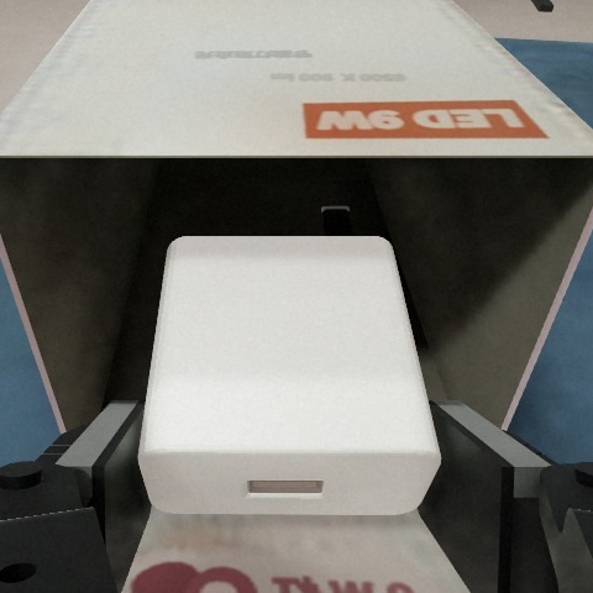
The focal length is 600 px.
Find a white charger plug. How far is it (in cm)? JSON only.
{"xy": [267, 425], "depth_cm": 9.8}
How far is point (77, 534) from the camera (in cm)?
4.5
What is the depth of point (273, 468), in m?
0.099
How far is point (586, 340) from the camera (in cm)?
19.2
